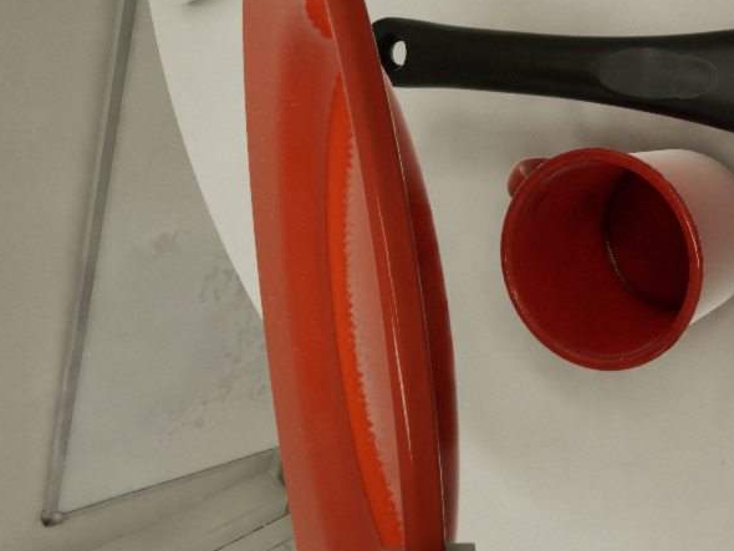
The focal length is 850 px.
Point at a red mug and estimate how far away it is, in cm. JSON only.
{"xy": [678, 231], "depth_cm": 40.1}
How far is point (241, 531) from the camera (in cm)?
167.9
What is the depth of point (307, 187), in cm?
32.6
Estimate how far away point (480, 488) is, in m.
0.522
